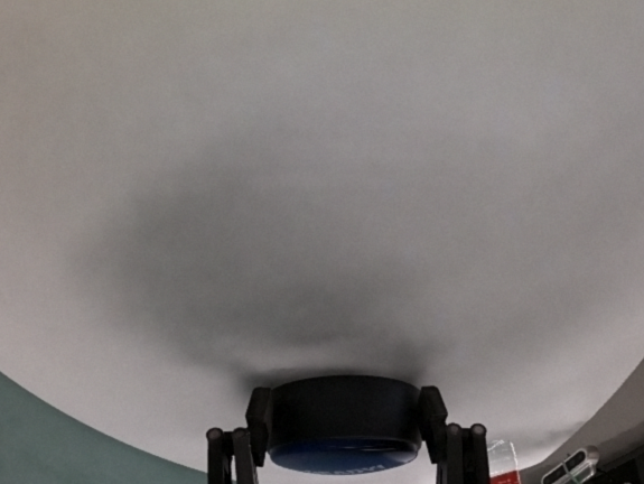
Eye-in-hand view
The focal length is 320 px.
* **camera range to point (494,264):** 0.085 m.
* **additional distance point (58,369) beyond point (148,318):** 0.050 m.
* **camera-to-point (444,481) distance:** 0.080 m.
